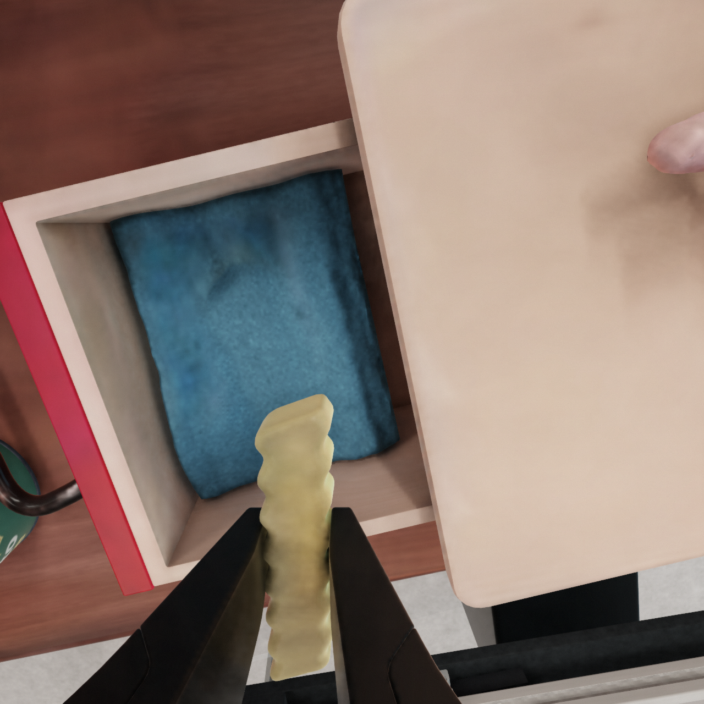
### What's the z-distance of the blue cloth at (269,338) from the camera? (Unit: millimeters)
~174 mm

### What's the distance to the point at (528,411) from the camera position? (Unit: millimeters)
~121 mm

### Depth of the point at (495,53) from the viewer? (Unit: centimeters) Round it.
~10 cm

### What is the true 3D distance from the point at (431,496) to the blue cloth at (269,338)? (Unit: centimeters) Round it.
~8 cm

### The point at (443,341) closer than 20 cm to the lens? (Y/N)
Y

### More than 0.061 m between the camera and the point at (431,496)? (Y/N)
Y

